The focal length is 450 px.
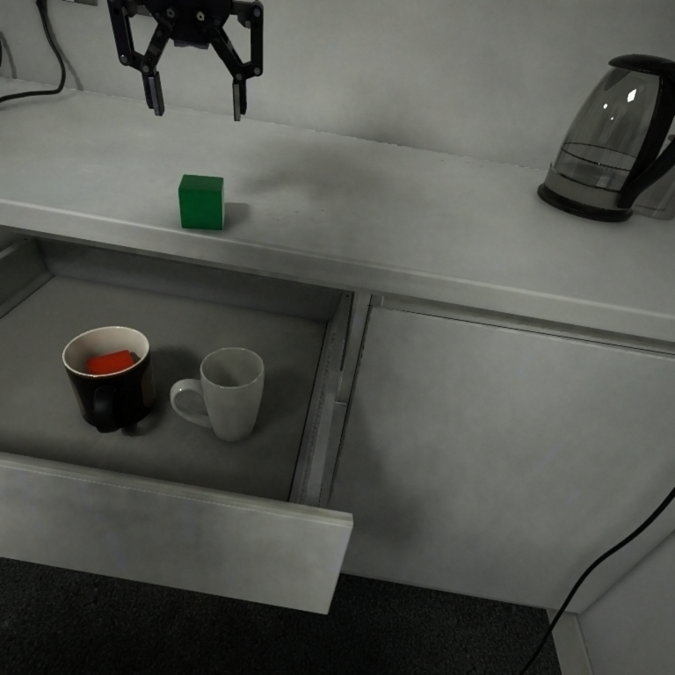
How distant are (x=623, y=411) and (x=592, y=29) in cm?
71.6

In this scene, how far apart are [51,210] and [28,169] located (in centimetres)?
14.2

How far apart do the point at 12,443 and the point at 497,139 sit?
1011mm

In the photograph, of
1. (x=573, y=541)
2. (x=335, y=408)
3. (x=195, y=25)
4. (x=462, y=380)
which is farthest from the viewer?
(x=573, y=541)

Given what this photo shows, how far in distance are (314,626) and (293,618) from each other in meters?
0.051

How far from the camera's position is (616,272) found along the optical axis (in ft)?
2.017

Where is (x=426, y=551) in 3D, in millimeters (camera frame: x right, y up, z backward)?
(182, -438, -912)

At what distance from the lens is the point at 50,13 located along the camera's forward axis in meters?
0.915

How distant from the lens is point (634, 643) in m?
0.826

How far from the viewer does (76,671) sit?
0.902m

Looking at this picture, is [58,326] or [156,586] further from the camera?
[156,586]

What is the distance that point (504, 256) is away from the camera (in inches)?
23.86

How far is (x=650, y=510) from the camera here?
0.752 metres

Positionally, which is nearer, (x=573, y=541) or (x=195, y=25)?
(x=195, y=25)

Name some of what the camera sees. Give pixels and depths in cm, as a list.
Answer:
- green cube (207,194): 52.2 cm
- black mug (122,394): 50.7 cm
- black power cord (8,97): 82.7 cm
- clear glass kettle (620,119): 69.4 cm
- white mug (228,389): 47.6 cm

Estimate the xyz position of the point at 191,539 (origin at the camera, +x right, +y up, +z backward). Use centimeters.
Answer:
(-12.2, -16.8, -37.2)

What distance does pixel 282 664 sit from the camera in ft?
3.138

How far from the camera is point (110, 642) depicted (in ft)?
3.108
